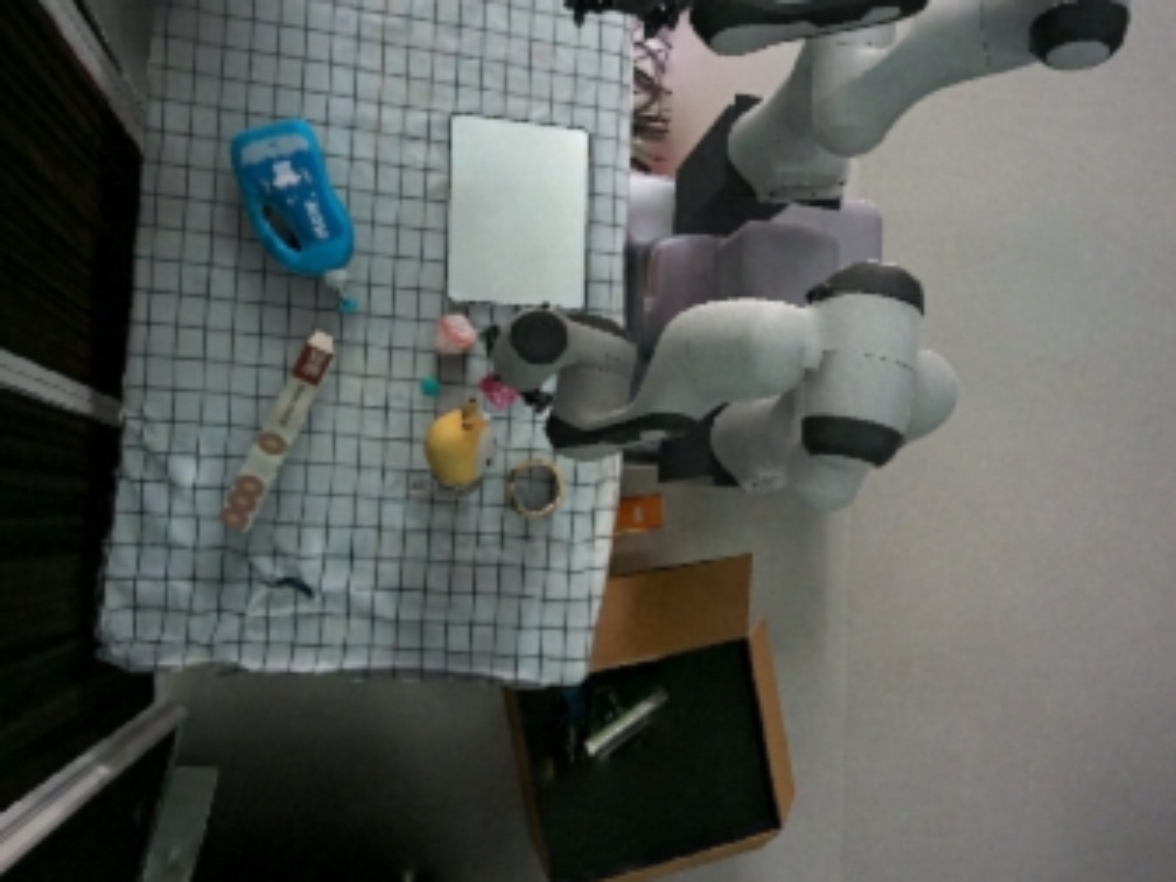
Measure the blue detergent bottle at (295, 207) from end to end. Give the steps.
True span ≈ 22.3 cm
Opposite edges: (260, 126), (323, 272)
Span in the image = sqrt((323 - 260)^2 + (272 - 126)^2) = 159 px
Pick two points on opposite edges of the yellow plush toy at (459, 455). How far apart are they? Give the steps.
True span ≈ 9.9 cm
Opposite edges: (423, 443), (489, 466)
Span in the image = sqrt((489 - 423)^2 + (466 - 443)^2) = 70 px
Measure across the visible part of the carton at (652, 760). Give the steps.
True span ≈ 62.7 cm
Opposite edges: (618, 574), (674, 874)
Span in the image = sqrt((674 - 618)^2 + (874 - 574)^2) = 305 px
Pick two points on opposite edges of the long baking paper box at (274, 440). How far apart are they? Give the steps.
True span ≈ 31.4 cm
Opposite edges: (231, 527), (327, 336)
Span in the image = sqrt((327 - 231)^2 + (527 - 336)^2) = 214 px
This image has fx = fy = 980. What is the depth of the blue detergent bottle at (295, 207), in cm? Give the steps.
Distance from the camera = focal length * true span / span in the image = 980 * 22.3 / 159 = 137.4 cm
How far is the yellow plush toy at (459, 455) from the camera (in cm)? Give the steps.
Distance from the camera = focal length * true span / span in the image = 980 * 9.9 / 70 = 138.6 cm
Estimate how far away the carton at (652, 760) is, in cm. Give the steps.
Distance from the camera = focal length * true span / span in the image = 980 * 62.7 / 305 = 201.5 cm
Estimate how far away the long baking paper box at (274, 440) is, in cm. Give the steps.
Distance from the camera = focal length * true span / span in the image = 980 * 31.4 / 214 = 143.8 cm
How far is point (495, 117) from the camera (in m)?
1.560
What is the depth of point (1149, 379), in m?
2.657
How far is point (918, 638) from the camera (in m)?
2.467
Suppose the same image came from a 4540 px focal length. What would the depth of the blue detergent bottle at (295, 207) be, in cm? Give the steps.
Distance from the camera = focal length * true span / span in the image = 4540 * 22.3 / 159 = 636.7 cm
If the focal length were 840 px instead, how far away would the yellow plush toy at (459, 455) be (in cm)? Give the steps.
Distance from the camera = focal length * true span / span in the image = 840 * 9.9 / 70 = 118.8 cm
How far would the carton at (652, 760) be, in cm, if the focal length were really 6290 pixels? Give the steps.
Distance from the camera = focal length * true span / span in the image = 6290 * 62.7 / 305 = 1293.1 cm
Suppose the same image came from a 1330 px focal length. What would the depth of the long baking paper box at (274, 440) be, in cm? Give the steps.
Distance from the camera = focal length * true span / span in the image = 1330 * 31.4 / 214 = 195.1 cm
